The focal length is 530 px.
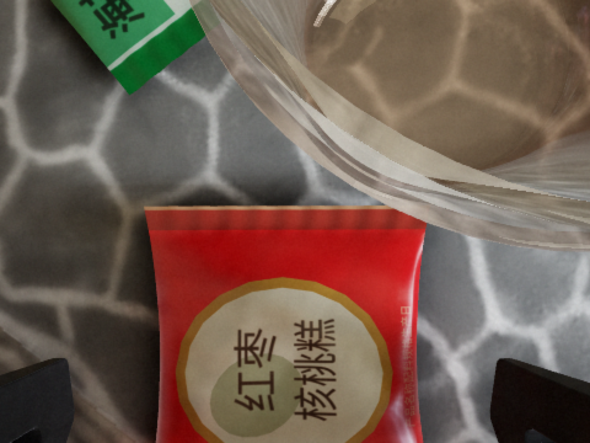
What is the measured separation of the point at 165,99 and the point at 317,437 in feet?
0.283

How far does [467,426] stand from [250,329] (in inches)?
2.23

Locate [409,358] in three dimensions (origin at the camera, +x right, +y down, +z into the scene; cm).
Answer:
(2.4, 2.9, 11.4)

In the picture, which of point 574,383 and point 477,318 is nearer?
point 574,383

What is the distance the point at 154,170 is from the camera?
0.129 metres

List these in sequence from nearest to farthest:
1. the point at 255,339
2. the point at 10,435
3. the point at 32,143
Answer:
the point at 10,435 < the point at 255,339 < the point at 32,143

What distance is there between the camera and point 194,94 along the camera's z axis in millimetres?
132

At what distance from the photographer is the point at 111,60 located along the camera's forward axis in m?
0.128

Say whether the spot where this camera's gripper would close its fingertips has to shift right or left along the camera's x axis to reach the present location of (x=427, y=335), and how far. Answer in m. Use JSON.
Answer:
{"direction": "right", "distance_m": 0.034}

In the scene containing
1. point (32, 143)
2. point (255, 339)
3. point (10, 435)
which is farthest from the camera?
point (32, 143)

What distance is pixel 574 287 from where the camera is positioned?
12.8 centimetres

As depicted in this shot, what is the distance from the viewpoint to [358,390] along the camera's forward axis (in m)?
0.108

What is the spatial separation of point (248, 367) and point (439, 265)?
5.1 cm

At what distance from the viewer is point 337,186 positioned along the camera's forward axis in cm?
13.0

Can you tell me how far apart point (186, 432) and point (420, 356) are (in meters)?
0.056

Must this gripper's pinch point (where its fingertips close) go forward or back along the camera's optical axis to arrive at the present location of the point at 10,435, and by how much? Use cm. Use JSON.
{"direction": "back", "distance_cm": 2.6}

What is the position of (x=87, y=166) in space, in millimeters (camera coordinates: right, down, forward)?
(-51, -13, 129)

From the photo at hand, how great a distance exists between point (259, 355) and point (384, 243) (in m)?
0.036

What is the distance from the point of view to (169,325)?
0.373 ft

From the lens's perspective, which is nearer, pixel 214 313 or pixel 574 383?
pixel 574 383

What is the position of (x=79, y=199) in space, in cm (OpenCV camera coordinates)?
(-5.3, -0.5, 12.8)

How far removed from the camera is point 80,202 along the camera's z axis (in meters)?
0.128

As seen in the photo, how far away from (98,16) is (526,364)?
0.122m

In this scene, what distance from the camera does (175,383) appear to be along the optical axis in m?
0.111

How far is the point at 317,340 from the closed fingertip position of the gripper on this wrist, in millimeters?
12

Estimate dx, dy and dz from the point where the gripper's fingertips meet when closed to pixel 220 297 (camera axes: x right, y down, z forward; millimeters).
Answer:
(-13, -18, 2)

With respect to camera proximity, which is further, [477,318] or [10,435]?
[477,318]
